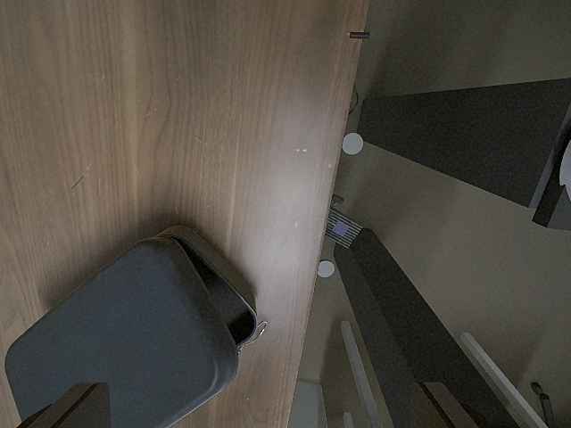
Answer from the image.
Distance of the dark grey zip case at pixel column 134, row 310 from camera < 10 cm? No.
which is nearer, pixel column 62, row 401 or pixel column 252, row 123 Pixel column 62, row 401 is closest.
Out of pixel column 510, row 114 and pixel column 66, row 101, which is closer in? That's pixel column 66, row 101.
So how far away from us is pixel column 504, row 68 in this picture? Estimated at 110.0 cm.
